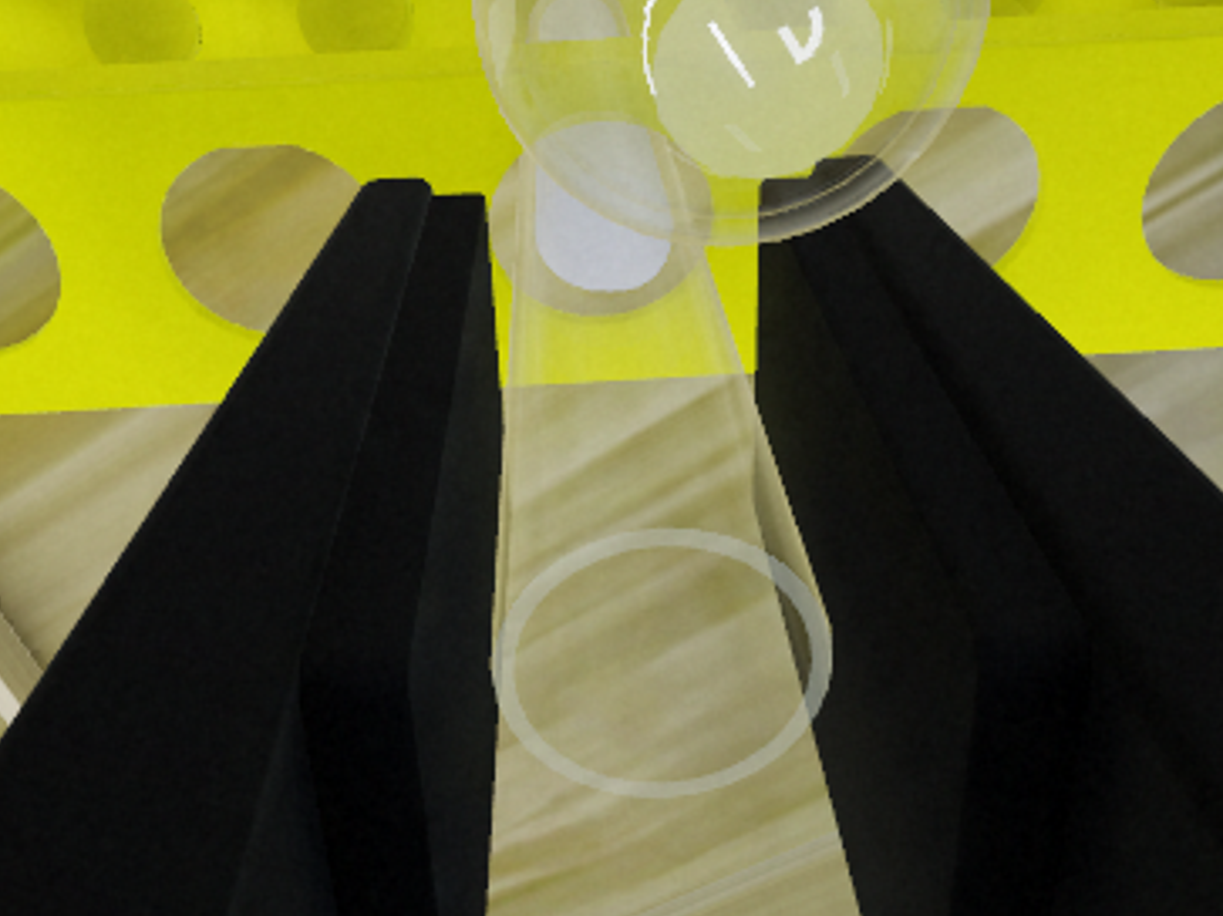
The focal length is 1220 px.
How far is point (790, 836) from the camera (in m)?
0.310
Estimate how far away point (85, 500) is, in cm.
24.6
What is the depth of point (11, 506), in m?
0.246
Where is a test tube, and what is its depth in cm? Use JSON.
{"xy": [658, 432], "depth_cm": 5.7}
